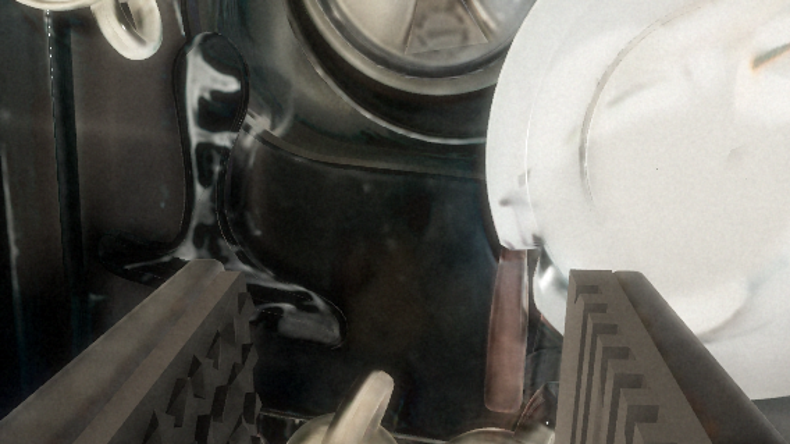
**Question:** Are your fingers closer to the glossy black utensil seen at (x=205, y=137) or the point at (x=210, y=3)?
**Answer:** The glossy black utensil seen at (x=205, y=137)

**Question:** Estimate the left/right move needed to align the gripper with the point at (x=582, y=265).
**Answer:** 70 mm to the right

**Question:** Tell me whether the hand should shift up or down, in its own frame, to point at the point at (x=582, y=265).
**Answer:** Down

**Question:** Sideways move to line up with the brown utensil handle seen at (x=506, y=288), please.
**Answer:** 35 mm to the right

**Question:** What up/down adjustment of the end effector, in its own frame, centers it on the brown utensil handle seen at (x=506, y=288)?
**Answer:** 118 mm down

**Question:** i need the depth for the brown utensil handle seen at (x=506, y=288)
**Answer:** 400 mm

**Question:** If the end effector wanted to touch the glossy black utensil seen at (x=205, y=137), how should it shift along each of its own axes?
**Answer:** 128 mm to the left, then 33 mm down, then 311 mm forward

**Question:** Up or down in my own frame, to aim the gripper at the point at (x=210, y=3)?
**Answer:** Up

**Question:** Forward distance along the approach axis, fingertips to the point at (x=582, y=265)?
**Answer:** 278 mm

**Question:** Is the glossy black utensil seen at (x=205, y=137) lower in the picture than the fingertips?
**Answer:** No

